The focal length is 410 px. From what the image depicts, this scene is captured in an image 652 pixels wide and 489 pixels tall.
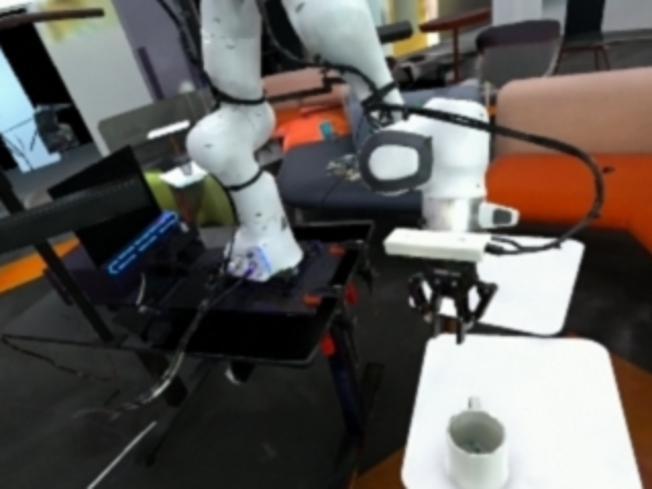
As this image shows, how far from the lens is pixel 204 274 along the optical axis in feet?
3.885

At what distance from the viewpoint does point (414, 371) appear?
1.671 m

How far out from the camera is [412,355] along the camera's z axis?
1.753 metres

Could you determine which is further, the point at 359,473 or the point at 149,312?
the point at 359,473

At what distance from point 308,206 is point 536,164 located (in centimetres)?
119.4

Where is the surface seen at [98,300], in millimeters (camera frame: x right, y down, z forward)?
(-662, 173, 1166)

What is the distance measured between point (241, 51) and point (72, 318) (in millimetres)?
883

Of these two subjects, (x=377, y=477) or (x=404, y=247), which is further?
(x=377, y=477)

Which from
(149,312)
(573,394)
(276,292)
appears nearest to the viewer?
(573,394)

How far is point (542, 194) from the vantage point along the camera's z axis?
5.905 ft

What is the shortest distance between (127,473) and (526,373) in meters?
1.522

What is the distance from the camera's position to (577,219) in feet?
5.575

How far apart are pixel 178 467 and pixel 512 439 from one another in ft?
4.292

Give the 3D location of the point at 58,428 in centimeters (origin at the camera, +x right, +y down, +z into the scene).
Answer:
(-125.1, 87.1, 179.2)

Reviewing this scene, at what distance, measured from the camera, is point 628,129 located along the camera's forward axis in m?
1.936

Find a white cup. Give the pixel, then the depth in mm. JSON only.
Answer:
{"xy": [490, 481], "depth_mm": 606}

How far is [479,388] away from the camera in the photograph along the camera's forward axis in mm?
807

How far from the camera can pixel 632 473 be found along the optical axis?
61.0 cm
